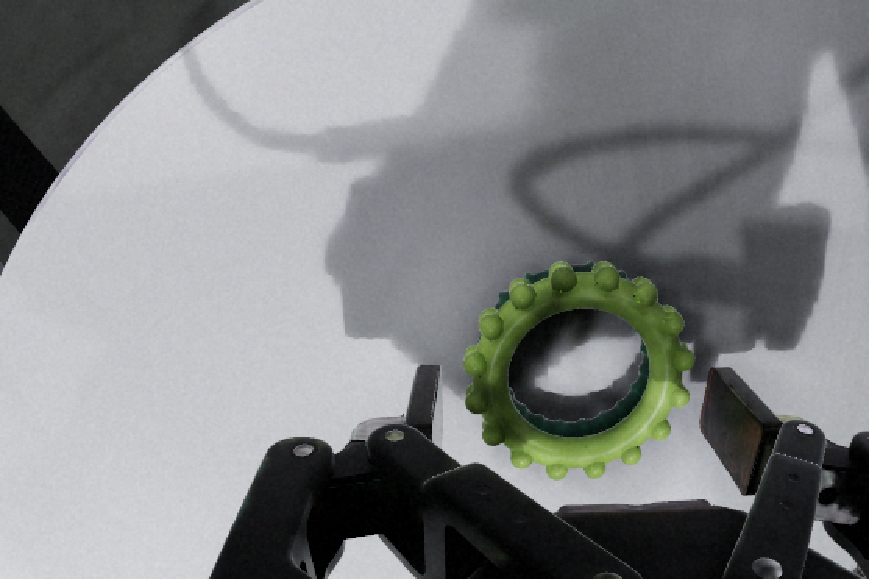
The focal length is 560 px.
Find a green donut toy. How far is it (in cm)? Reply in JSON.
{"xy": [504, 426], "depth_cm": 16.3}
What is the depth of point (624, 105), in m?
0.146
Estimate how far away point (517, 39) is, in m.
0.140
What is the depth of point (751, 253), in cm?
16.1
